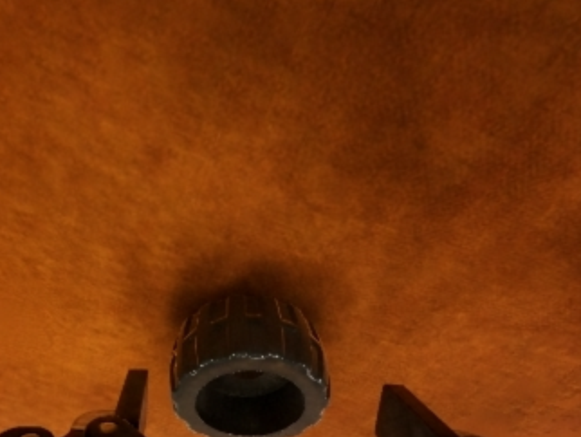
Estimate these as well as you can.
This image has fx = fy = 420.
- est. distance the spot at (419, 103) to the black ring at pixel (257, 342): 82 mm.
- the black ring at pixel (257, 342) depth value: 136 mm.
- more distant: the spot at (419, 259) or the spot at (98, 102): The spot at (419, 259).
- the spot at (379, 306) camera depth: 170 mm.
- camera range to the spot at (549, 297): 179 mm.
- the spot at (31, 201) depth (from camera): 128 mm.
- depth to the spot at (419, 103): 134 mm.
- viewer distance to the spot at (148, 250): 143 mm.
